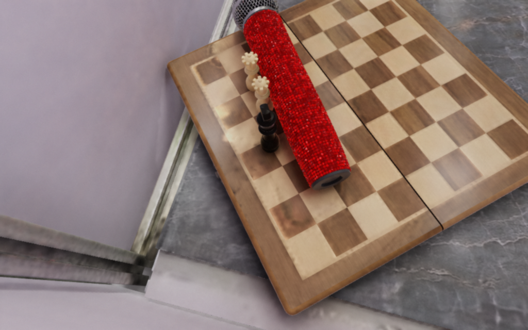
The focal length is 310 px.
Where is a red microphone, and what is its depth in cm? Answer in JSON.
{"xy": [288, 87], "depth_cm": 27.1}
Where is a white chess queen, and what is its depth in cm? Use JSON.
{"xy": [253, 66], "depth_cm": 29.3}
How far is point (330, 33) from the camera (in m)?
0.344
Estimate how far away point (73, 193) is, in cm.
25.0
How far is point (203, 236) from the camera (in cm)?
29.3
